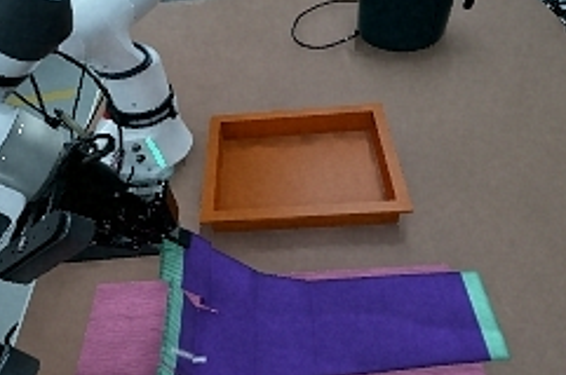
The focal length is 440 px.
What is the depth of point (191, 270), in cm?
53.1
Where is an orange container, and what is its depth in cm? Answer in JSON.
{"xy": [306, 188], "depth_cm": 84.8}
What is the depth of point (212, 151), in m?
0.868
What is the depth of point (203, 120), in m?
1.021
